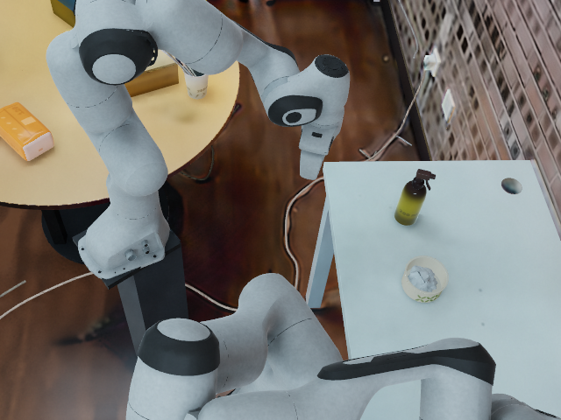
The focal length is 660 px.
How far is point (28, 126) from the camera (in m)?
1.757
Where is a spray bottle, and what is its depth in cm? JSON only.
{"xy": [413, 200], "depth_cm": 162.5}
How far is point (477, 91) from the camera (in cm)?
228.9
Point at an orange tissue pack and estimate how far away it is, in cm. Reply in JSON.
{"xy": [24, 132], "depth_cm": 174.7}
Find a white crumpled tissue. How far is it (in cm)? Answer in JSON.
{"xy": [426, 283], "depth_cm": 154.5}
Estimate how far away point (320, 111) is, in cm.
132.5
